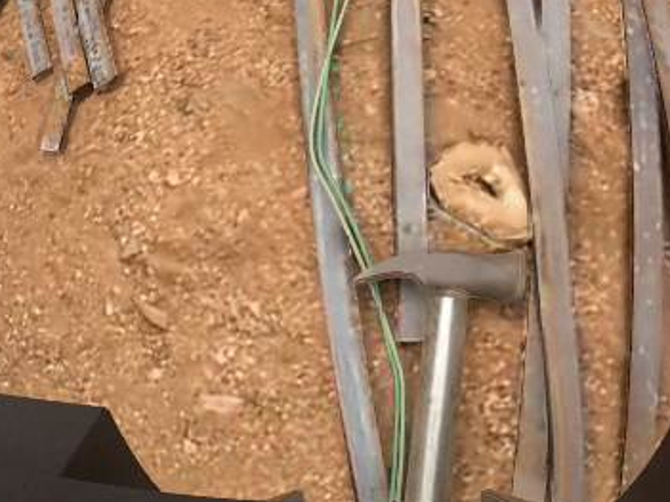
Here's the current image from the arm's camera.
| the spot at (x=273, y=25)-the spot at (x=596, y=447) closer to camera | the spot at (x=596, y=447) |
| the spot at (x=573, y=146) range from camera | 0.30 meters |
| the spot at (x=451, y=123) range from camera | 0.31 meters |
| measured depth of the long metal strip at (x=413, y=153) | 0.30 meters |
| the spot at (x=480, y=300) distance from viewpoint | 0.29 meters |
